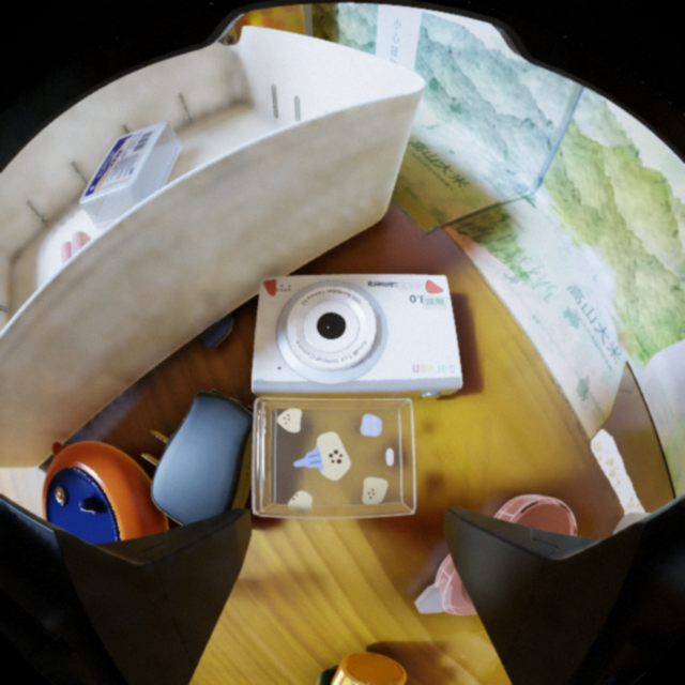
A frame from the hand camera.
Question: Quick one: in the hand's frame, is the clear case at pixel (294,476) up or down from the tool line, and how far? Say it as you would aloud.
Answer: up: thirteen millimetres

Question: Tell me whether the jaws would still fall short of the clear case once pushed 31 millimetres along their axis.
Answer: no

Question: how far do I still have to push forward to be even with the spot at pixel (109,349)
Say it as you would aloud.
Answer: thirteen millimetres

Question: Is the TCP nearer the spot at pixel (325,353) or the spot at pixel (236,140)?
Answer: the spot at pixel (325,353)

Question: Estimate how far the clear case sits to the left or right of the gripper tips. Say it as you would aloud.
Answer: left: nineteen millimetres

